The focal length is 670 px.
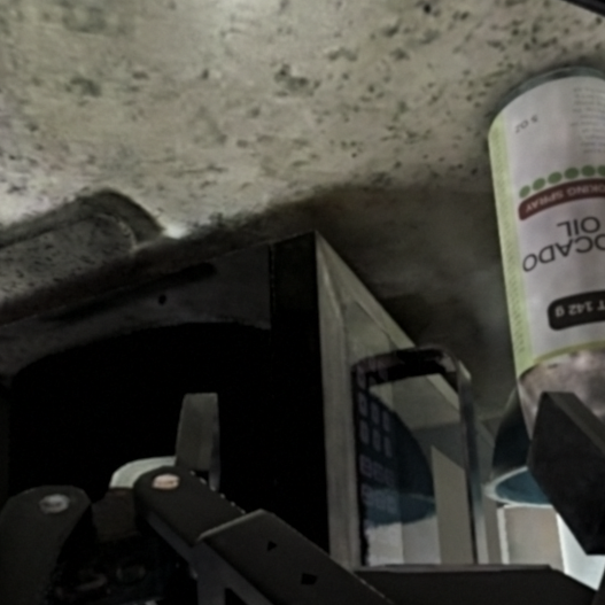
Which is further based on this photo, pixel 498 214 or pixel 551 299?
pixel 498 214

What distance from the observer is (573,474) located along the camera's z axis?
0.462 feet

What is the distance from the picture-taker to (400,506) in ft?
1.199

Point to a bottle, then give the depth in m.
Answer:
(545,145), 0.290 m

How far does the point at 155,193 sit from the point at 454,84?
150mm

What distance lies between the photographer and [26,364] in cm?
41.1

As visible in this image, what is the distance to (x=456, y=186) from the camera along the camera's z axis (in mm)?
371

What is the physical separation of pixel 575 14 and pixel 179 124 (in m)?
0.159

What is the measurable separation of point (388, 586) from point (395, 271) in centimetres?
36.4

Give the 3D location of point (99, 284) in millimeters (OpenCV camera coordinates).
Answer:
(-131, -8, 439)

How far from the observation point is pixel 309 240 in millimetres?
352

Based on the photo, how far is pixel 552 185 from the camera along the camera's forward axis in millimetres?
282

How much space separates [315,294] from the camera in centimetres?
33.8

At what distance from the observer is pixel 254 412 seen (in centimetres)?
32.5

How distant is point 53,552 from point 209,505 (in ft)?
0.083

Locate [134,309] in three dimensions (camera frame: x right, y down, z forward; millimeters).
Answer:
(-96, 7, 386)
